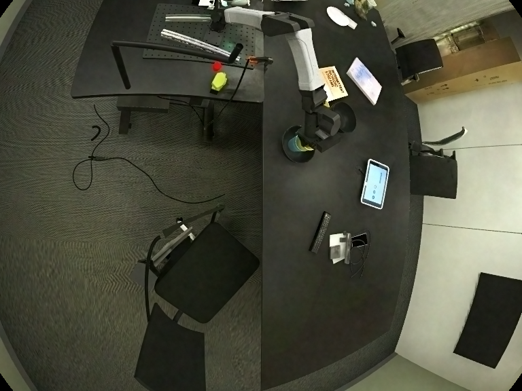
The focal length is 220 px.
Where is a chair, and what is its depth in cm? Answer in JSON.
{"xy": [416, 75], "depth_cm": 157.4}
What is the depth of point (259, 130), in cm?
169.6
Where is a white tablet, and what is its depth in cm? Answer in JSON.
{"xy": [376, 172], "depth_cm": 114.1}
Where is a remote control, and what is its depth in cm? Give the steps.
Location: (318, 233)
Opposite edges: (312, 252), (328, 212)
Apparent size = sqrt((328 - 312)**2 + (252 - 212)**2) = 43 px
Actual size ~ 21.2 cm
Depth = focal length * actual size / apparent size = 220 * 21.2 / 43 = 108.5 cm
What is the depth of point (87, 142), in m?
1.177
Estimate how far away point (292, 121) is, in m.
0.973
